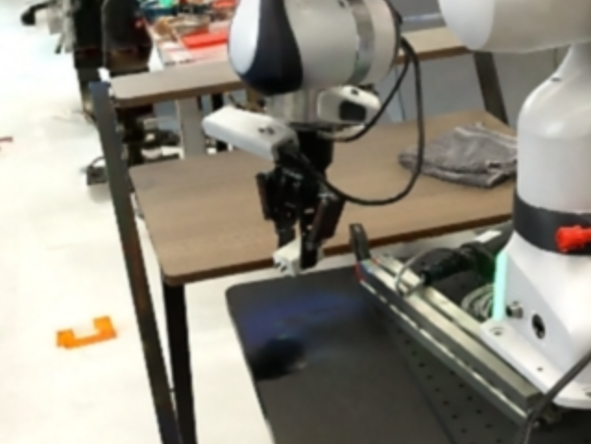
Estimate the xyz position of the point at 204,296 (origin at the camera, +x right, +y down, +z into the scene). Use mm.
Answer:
(-246, 202, 2927)

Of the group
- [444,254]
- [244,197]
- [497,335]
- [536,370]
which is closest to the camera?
[536,370]

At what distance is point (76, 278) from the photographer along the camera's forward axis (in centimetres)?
310.4

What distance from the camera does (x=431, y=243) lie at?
122.64 inches

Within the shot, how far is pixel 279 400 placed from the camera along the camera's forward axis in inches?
43.49

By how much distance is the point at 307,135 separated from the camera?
1.24 m

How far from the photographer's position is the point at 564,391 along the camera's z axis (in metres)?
0.94

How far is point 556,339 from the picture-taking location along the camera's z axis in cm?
96.4

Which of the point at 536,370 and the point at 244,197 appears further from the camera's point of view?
the point at 244,197

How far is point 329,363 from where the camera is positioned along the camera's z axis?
1.16 metres

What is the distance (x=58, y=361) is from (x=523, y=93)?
129.7 centimetres

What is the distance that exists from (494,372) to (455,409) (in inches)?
2.14

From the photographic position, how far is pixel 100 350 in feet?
8.87

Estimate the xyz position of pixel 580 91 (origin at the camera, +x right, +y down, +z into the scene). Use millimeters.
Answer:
(246, -111, 952)

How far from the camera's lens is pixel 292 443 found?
103.5cm

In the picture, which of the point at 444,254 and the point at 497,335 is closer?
the point at 497,335

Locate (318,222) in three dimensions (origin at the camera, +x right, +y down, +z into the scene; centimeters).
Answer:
(2.6, 0.2, 125.2)

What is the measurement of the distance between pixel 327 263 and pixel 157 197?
141.8 cm

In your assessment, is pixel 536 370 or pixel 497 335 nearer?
pixel 536 370

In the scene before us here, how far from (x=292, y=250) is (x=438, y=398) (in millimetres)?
321

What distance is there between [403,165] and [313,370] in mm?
601

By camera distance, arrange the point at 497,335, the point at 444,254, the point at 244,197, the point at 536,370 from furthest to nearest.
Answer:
the point at 244,197
the point at 444,254
the point at 497,335
the point at 536,370

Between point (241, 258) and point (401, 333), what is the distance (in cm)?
32.6
